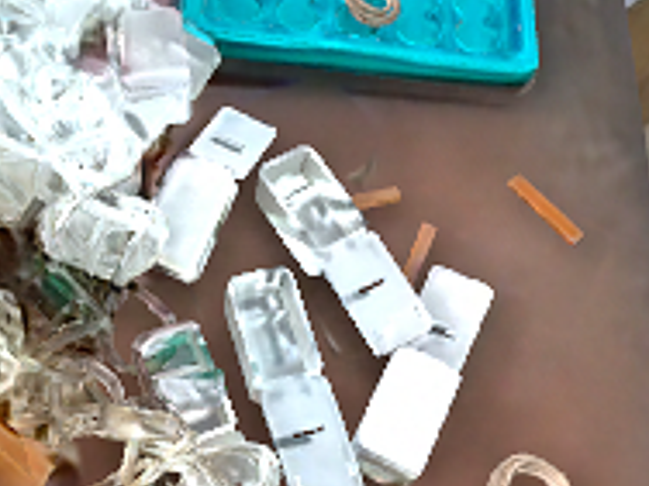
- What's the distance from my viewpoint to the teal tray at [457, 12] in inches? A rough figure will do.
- Around 11 in
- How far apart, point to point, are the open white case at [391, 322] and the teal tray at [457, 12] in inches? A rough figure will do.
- Around 4 in
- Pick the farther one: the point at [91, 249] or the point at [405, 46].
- The point at [405, 46]
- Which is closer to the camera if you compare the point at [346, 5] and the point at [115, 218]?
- The point at [115, 218]
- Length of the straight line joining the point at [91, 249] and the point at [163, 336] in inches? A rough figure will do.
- Around 1 in
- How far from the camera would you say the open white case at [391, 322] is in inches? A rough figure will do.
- Around 9 in
